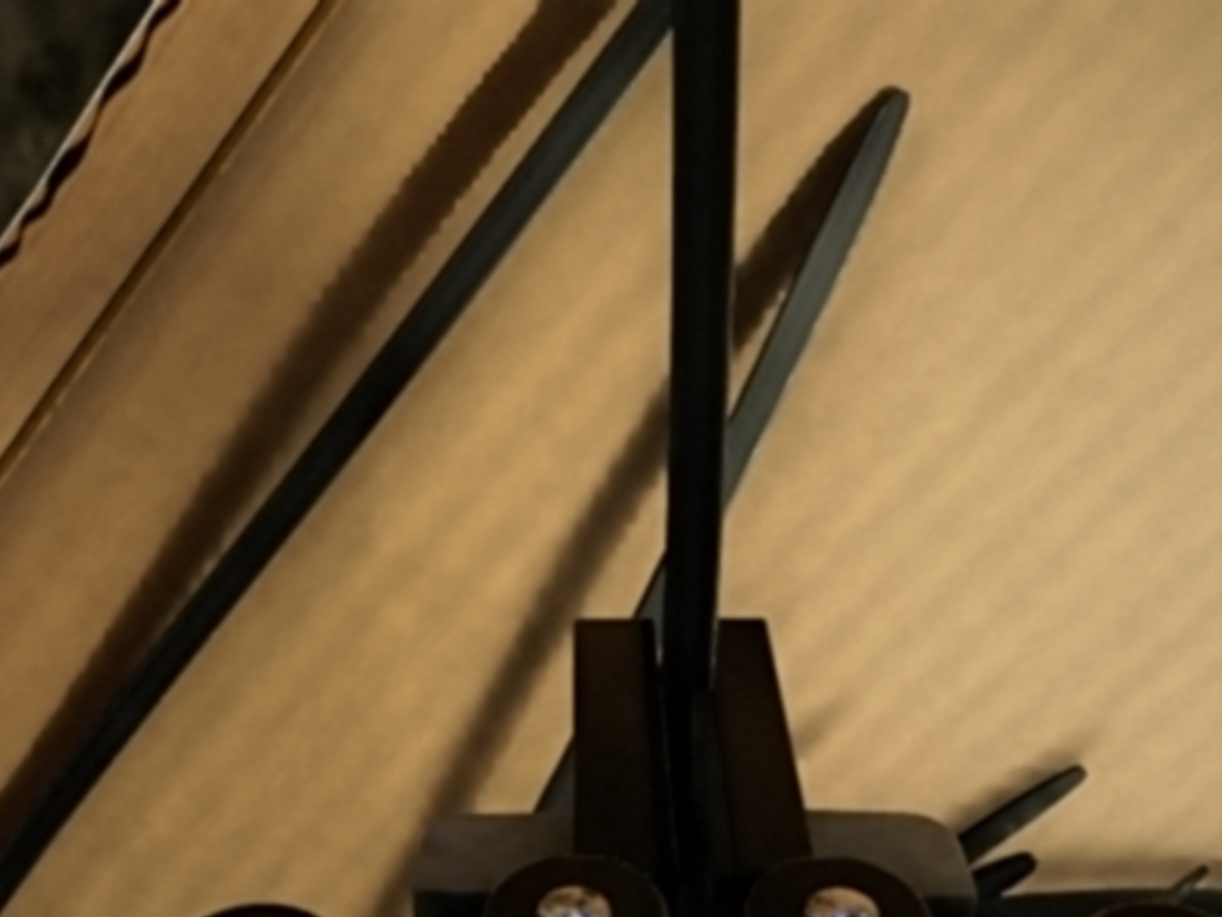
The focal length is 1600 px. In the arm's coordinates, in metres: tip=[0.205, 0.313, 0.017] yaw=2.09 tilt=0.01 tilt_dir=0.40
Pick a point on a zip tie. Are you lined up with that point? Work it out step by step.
Zip tie: at (800, 331)
Spot straight below the gripper: (659, 563)
Error right in the image ≈ 0.014 m
Error up in the image ≈ 0.025 m
Image right, in the arm's axes = (cos(yaw), sin(yaw)) = (cos(2.09), sin(2.09)) = (-0.496, 0.868)
Image up, in the arm's axes = (-sin(yaw), cos(yaw)) = (-0.868, -0.496)
Move = error right × image right + error up × image up = 0.014 × (-0.496, 0.868) + 0.025 × (-0.868, -0.496) = (-0.029, 0.000) m
Target = tip + move = (0.205, 0.313) + (-0.029, 0.000) = (0.176, 0.313) m
Length of the move = √((-0.029)² + 0.000²) = 0.029 m
Lined up (within 0.02 m)? 0.029 ≥ 0.02, so no
